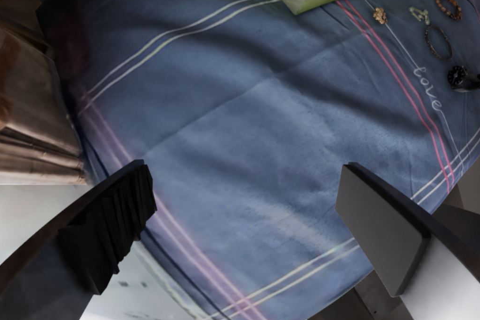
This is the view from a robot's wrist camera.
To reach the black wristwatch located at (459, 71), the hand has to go right.
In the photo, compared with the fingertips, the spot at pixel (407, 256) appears lower.
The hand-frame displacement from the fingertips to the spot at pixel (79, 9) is 234 mm to the left, 188 mm up and 207 mm forward.
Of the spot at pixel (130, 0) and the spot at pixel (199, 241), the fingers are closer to the spot at pixel (199, 241).
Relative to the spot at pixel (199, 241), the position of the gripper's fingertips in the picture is higher.
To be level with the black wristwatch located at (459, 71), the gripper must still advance 167 mm.
